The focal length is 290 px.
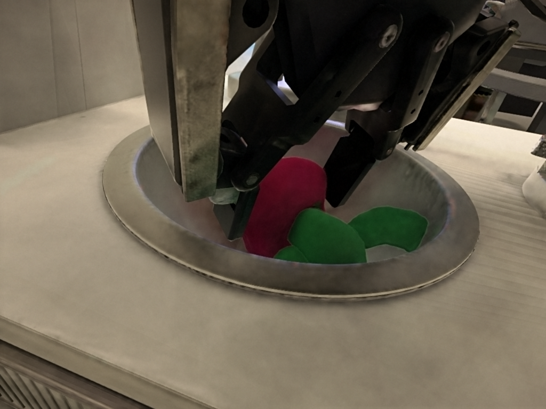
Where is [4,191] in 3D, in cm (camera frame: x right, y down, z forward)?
(-9.0, -0.4, 9.6)

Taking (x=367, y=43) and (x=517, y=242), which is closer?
(x=367, y=43)

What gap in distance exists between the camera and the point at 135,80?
0.669ft

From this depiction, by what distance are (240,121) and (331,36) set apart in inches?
1.52

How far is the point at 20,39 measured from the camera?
0.428ft

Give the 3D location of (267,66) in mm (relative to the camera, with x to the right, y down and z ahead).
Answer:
(-2, -48, 99)

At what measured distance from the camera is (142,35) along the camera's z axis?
0.221 feet

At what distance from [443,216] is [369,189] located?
70 millimetres

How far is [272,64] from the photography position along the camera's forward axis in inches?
3.91

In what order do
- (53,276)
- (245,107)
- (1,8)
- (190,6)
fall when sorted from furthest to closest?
(1,8) → (245,107) → (53,276) → (190,6)

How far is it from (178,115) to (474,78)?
12.5 cm

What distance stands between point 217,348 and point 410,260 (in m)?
0.061

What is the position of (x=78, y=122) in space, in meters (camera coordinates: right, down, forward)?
(-0.105, -0.045, 0.155)

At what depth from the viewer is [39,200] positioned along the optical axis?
0.310ft

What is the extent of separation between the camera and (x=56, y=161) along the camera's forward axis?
0.385 feet

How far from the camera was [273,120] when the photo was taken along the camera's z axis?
0.089 m

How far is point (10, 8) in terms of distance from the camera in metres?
0.124

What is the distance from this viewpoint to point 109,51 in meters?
0.177

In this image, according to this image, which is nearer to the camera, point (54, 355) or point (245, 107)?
point (54, 355)

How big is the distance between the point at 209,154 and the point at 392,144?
9.8 cm

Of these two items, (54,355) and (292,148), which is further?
(292,148)

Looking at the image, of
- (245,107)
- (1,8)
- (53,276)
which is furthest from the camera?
(1,8)

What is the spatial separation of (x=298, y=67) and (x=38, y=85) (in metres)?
0.139
